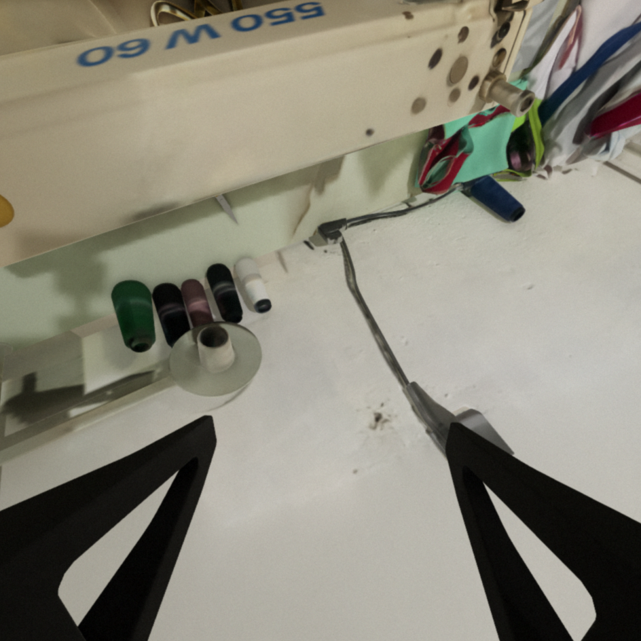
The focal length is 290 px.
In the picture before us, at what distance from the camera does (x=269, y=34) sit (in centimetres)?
17.7

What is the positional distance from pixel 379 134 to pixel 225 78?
0.383ft

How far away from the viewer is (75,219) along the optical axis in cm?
19.0

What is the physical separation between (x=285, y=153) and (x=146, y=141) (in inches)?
3.39

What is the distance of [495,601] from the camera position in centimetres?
7.6

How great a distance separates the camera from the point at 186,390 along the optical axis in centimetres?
39.4

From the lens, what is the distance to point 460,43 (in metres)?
0.205

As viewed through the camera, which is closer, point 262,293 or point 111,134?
point 111,134

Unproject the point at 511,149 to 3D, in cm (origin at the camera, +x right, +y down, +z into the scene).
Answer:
(40.4, -35.7, 61.3)

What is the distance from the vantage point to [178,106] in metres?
0.170

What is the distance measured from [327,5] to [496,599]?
0.301 meters

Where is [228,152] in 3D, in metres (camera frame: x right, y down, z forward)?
(-0.060, -0.110, 0.198)

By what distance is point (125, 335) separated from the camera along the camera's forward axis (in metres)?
0.429

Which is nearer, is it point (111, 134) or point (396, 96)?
point (111, 134)

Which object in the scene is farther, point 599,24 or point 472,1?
point 599,24

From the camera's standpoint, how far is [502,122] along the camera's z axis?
1.791ft

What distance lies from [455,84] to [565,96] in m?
0.502
